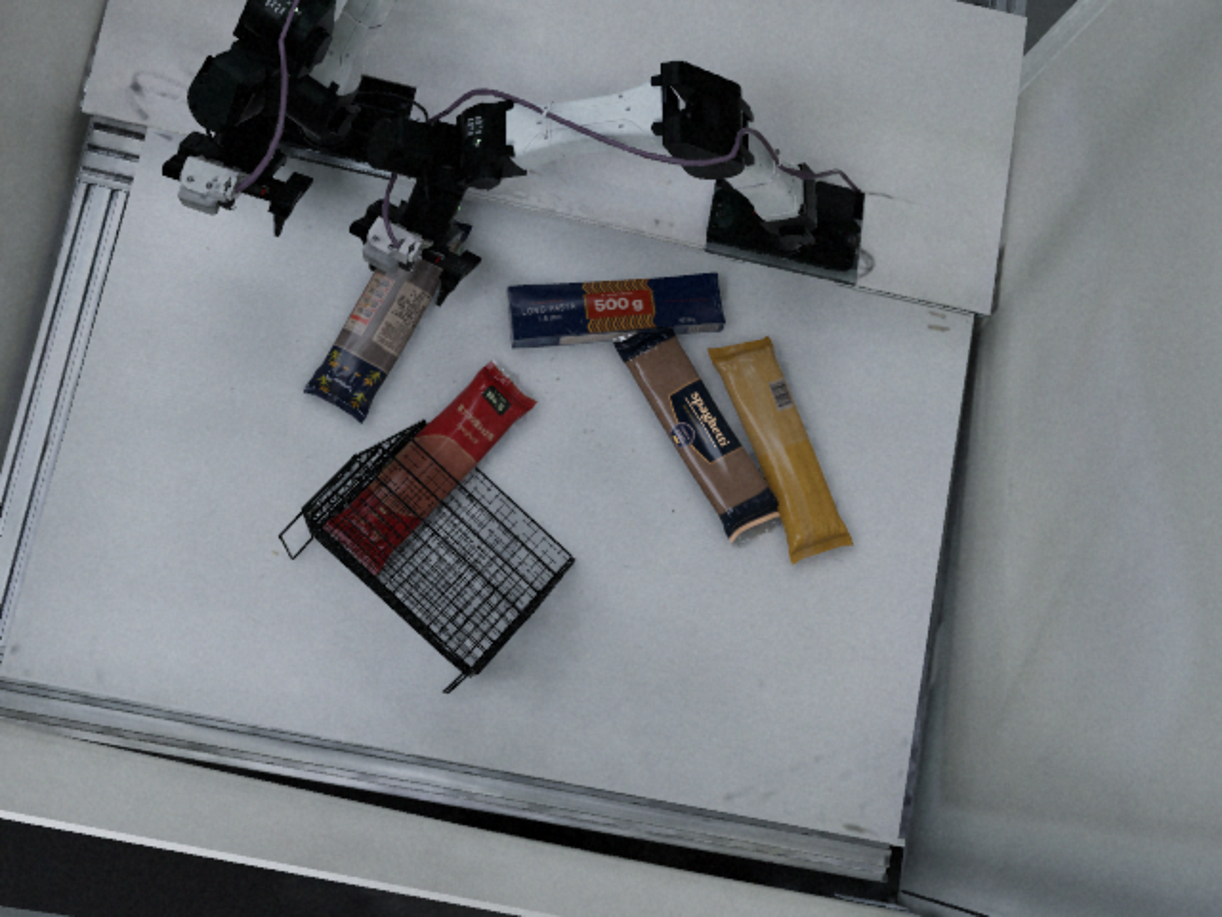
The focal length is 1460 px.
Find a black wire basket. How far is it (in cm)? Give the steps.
Location: (354, 564)
Opposite edges: (338, 471), (517, 631)
Size in pixels = √((517 − 338)² + (631 − 471)²) = 240 px
True size ≈ 25.8 cm
Depth = focal length × true size / size in pixels = 1460 × 25.8 / 240 = 156.9 cm
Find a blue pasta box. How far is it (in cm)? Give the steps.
Location: (537, 312)
Opposite edges: (508, 317), (721, 303)
Size in pixels = √((721 − 508)² + (317 − 303)²) = 213 px
True size ≈ 27.5 cm
Depth = focal length × true size / size in pixels = 1460 × 27.5 / 213 = 188.5 cm
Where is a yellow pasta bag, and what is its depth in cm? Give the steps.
Location: (802, 482)
Opposite edges: (739, 344), (821, 551)
Size in pixels = √((821 − 739)² + (551 − 344)²) = 223 px
True size ≈ 28.7 cm
Depth = focal length × true size / size in pixels = 1460 × 28.7 / 223 = 187.9 cm
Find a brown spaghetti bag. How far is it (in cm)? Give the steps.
Location: (732, 497)
Opposite edges: (641, 332), (761, 532)
Size in pixels = √((761 − 641)² + (532 − 332)²) = 233 px
True size ≈ 29.7 cm
Depth = focal length × true size / size in pixels = 1460 × 29.7 / 233 = 186.1 cm
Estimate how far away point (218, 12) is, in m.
1.870
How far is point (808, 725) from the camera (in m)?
1.828
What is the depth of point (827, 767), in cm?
182.2
